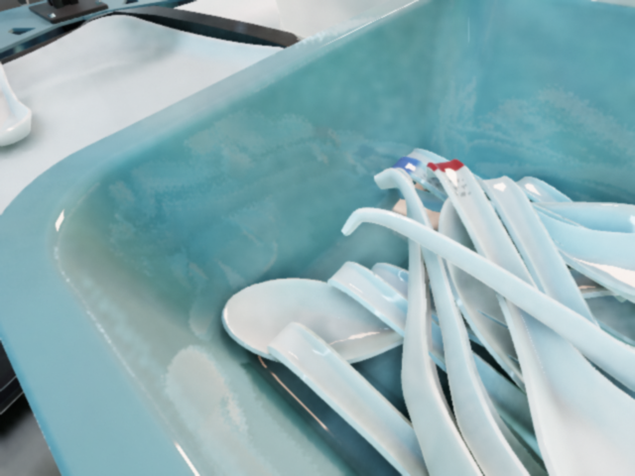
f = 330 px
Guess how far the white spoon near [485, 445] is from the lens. 8.8 cm
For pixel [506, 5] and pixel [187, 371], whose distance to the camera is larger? pixel [506, 5]
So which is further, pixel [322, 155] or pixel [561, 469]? pixel [322, 155]
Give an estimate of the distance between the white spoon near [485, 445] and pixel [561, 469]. 1.7 cm
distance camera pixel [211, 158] 10.1 cm
